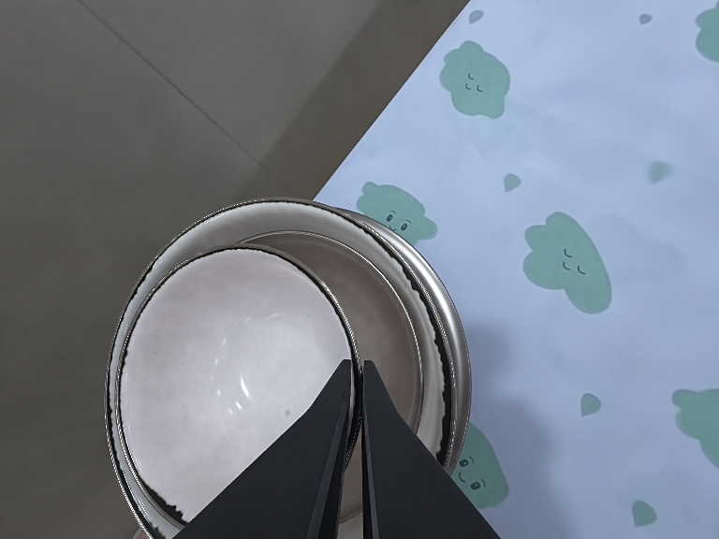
(1) Distance from pixel [449, 410] to pixel [429, 310]?
(A) 7.4 in
(B) 4.3 in
(C) 2.5 in
(D) 1.4 in
Solution: (D) 1.4 in
(2) Do you think pixel [429, 310] or pixel [138, 288] is closer to the camera?
(A) pixel [429, 310]
(B) pixel [138, 288]
Solution: (A) pixel [429, 310]
(3) Pixel [449, 410] or pixel [248, 313], farther from camera?
(A) pixel [449, 410]
(B) pixel [248, 313]
Solution: (B) pixel [248, 313]
